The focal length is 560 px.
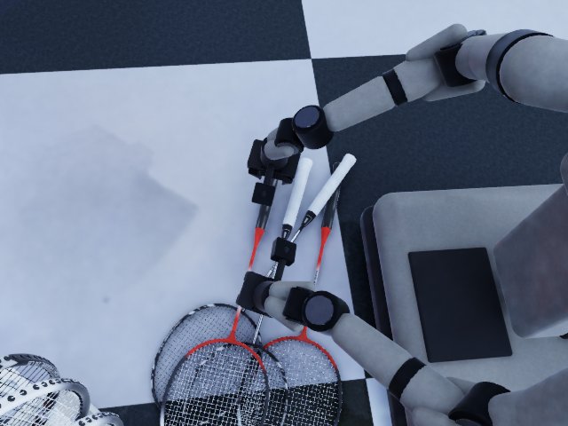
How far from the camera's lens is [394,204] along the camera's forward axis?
3.539 ft

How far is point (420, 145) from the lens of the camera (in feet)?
4.483

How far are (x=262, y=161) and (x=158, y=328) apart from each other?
40.0cm

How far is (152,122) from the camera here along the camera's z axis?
52.75 inches

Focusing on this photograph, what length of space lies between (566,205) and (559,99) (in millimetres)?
158

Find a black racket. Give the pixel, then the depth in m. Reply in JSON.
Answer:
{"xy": [317, 202], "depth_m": 1.235}

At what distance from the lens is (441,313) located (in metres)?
0.988

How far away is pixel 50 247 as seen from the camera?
119.8 centimetres

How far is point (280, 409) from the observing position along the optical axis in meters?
1.065

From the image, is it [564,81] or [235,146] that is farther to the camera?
[235,146]

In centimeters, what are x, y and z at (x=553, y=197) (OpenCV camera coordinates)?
(37.5, -2.2, 78.5)

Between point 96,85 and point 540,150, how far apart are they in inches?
43.18

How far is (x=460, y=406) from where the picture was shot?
716mm

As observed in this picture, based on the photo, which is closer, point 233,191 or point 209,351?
point 209,351

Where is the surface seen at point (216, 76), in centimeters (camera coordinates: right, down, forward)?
(-16.9, -33.9, 140.7)

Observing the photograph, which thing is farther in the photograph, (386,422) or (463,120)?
(463,120)

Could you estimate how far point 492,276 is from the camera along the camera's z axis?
1.023m

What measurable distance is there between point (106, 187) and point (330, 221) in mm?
504
